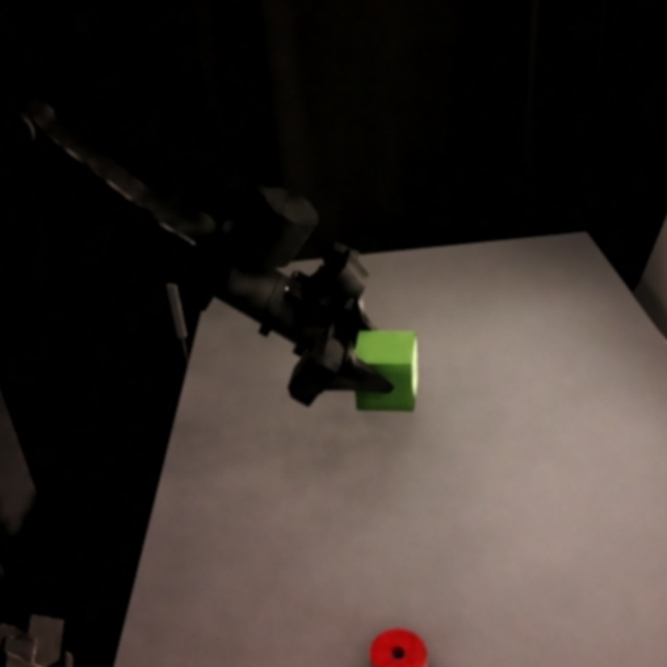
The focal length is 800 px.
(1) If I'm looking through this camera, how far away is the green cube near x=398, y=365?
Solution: 80.1 cm
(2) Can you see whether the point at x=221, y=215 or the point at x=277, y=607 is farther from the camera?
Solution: The point at x=221, y=215
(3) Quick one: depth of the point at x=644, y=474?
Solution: 79.0 cm
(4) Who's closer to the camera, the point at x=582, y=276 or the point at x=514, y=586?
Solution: The point at x=514, y=586
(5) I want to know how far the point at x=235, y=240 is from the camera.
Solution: 76.8 cm
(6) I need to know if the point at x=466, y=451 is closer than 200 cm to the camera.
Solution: Yes
